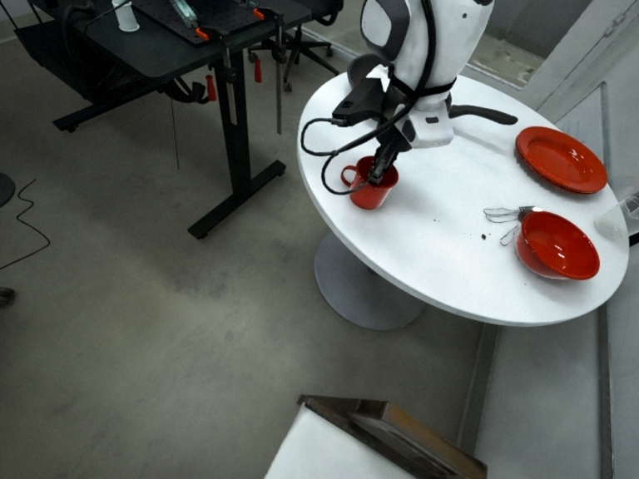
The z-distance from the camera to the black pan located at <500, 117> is 76.4 cm.
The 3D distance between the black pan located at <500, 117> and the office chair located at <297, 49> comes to 179.8 cm.
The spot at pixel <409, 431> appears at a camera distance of 53.5 cm.
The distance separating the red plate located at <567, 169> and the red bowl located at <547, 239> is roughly 31.2 cm.
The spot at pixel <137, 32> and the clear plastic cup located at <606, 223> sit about 123.6 cm from each other.
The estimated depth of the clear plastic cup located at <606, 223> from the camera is 69.8 cm.
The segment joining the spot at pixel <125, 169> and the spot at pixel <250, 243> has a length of 76.6 cm.
